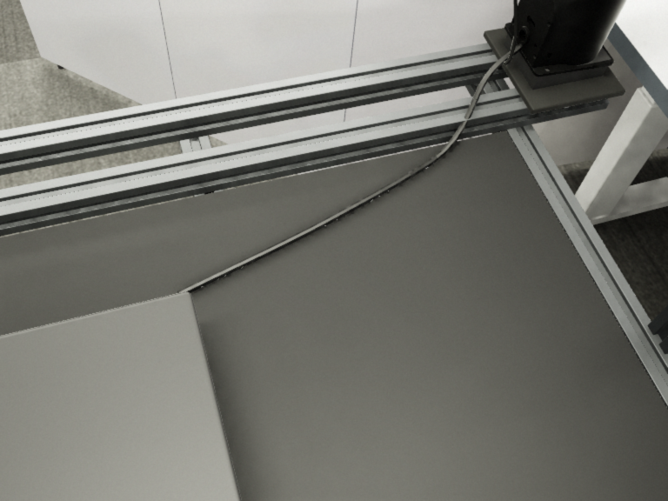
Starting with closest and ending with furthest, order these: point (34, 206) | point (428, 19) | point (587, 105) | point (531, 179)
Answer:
point (34, 206) → point (531, 179) → point (587, 105) → point (428, 19)

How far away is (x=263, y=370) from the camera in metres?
0.59

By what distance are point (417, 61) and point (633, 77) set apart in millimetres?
859

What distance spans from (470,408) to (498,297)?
0.364 ft

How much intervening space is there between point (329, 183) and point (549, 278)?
229 mm

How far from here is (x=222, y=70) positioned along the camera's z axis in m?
1.43

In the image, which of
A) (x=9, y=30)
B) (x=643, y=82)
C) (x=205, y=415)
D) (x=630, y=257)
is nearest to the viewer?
(x=205, y=415)

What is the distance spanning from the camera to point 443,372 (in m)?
0.60

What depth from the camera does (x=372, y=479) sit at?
1.795ft

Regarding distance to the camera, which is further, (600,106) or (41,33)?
(41,33)

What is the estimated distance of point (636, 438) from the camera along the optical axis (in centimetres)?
57.8

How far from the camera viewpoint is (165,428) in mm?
488

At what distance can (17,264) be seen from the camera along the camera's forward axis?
2.060 ft

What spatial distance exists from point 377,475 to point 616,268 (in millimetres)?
310

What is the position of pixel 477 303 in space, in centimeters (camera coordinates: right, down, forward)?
(13.0, 4.8, 63.7)

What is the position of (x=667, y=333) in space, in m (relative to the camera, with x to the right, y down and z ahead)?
(0.295, 0.073, 0.624)

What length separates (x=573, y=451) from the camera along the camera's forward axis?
1.867 feet

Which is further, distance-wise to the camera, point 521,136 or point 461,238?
point 521,136

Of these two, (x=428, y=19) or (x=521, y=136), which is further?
(x=428, y=19)

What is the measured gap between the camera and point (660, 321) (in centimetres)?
62.2

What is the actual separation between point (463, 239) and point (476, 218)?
0.03m

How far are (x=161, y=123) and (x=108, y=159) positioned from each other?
966 mm

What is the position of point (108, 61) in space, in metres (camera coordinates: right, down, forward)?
(-0.513, -0.430, 1.603)
